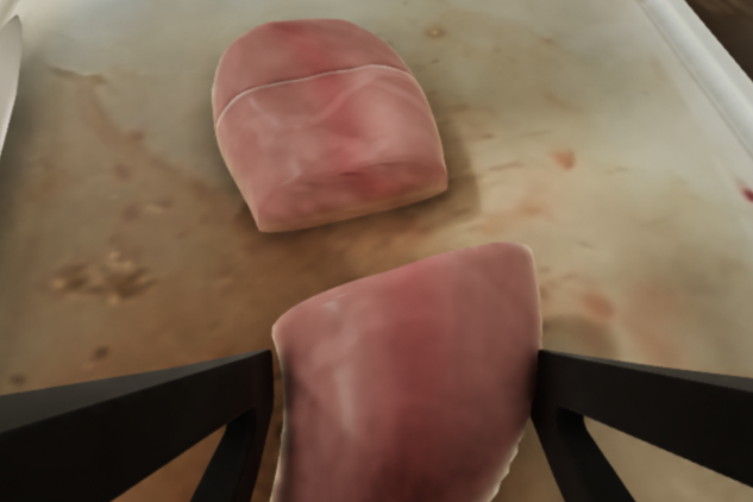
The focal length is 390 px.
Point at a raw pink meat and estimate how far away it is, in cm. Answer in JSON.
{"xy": [441, 428], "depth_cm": 7.2}
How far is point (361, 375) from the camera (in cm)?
7.6
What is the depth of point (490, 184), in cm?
16.0
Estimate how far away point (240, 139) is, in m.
0.142
